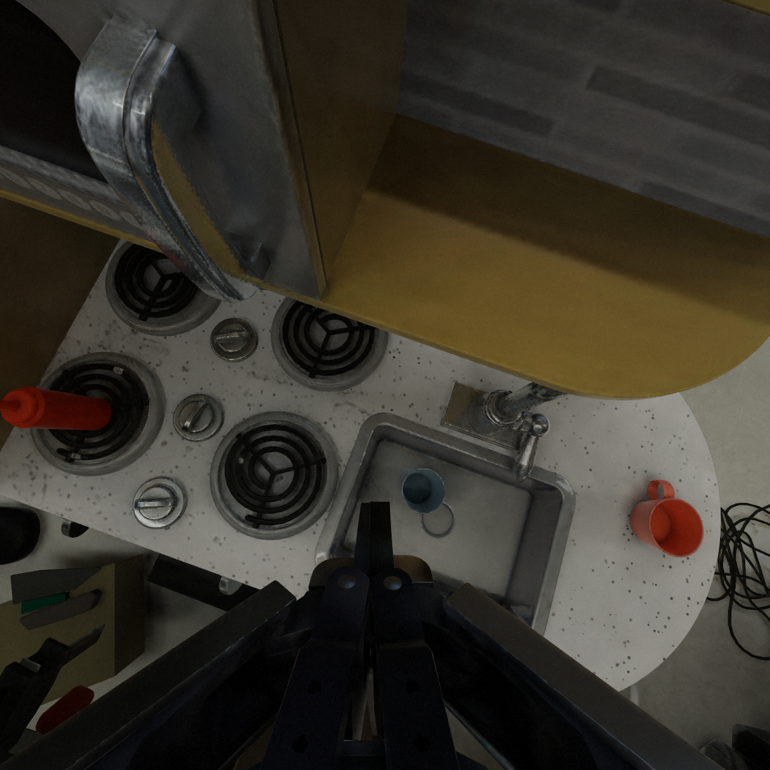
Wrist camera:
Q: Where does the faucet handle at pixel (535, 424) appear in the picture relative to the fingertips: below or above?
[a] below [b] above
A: b
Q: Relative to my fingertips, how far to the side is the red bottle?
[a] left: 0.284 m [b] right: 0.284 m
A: a
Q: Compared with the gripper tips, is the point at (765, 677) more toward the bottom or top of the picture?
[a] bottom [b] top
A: a
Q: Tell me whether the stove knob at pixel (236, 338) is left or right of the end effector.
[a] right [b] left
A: b
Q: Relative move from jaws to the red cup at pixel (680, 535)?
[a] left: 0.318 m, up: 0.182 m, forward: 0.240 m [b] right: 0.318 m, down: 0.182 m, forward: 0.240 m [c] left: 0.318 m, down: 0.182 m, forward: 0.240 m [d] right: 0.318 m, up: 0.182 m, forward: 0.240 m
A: b
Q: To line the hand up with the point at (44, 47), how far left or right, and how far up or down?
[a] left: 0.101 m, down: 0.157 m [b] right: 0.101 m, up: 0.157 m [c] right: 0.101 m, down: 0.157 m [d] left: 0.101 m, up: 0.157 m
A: d
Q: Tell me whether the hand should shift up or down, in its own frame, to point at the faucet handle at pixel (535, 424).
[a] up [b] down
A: b
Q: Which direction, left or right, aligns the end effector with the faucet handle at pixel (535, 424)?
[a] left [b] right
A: b
